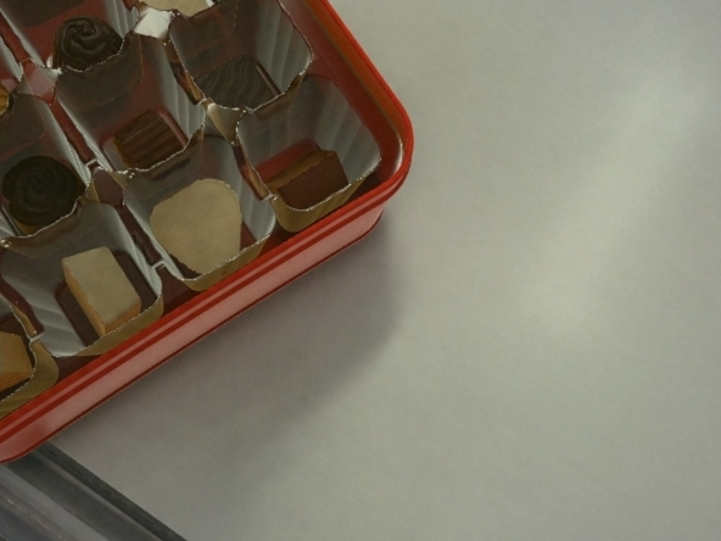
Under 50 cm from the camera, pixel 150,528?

Yes

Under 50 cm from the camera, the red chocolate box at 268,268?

Yes

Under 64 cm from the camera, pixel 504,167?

Yes

